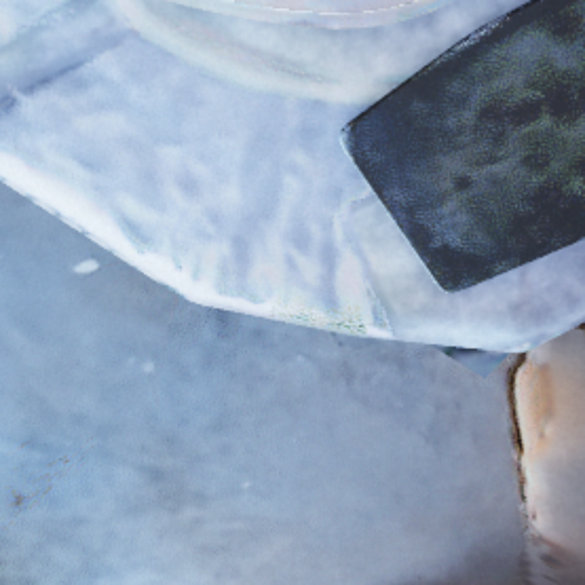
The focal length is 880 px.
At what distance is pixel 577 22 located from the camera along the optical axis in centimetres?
38.8

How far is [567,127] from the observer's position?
0.414 m

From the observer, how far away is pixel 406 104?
414 mm

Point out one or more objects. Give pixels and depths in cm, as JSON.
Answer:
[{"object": "dark rectangular slab", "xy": [526, 98], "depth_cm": 40.8}]

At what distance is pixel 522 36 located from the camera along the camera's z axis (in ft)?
1.291

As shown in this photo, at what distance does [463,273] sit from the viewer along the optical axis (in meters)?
0.459

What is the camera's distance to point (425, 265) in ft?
1.502

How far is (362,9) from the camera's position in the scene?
14.98 inches
